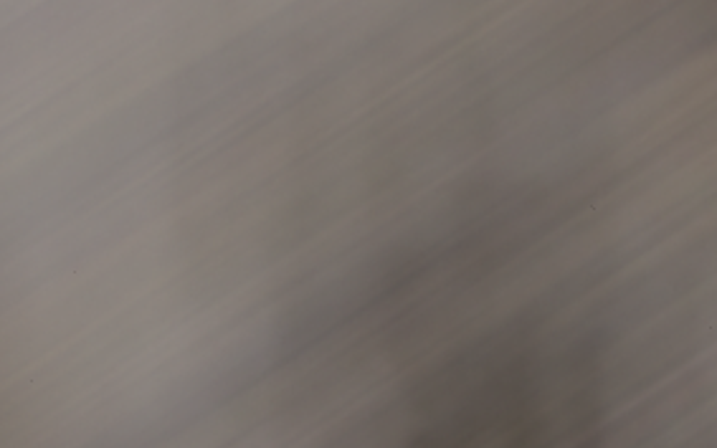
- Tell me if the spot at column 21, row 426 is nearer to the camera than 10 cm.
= Nope
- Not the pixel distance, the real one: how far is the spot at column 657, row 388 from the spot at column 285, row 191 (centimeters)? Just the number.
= 4.6
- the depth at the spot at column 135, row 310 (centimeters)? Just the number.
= 20.9
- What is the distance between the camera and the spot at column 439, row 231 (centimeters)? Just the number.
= 21.0
